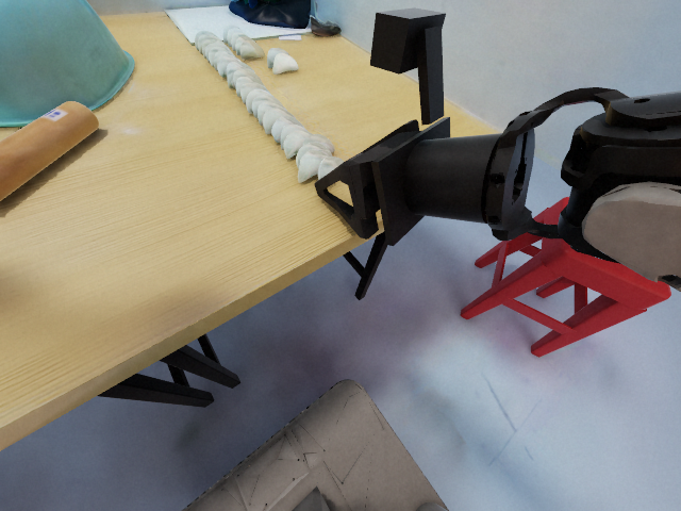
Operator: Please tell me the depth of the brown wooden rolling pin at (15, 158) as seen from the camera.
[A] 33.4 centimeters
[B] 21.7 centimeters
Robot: [B]
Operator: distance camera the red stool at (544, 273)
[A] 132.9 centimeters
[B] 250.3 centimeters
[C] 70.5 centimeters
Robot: [C]
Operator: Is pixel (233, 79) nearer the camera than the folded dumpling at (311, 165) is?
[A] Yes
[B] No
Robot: [B]
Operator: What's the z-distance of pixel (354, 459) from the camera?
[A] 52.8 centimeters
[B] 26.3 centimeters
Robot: [A]
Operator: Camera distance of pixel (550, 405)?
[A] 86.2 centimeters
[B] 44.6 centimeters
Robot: [A]
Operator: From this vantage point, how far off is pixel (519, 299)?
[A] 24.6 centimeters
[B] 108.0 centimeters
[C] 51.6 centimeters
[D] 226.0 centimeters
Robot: [B]
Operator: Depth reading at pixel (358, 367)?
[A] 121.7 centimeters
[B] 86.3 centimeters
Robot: [B]
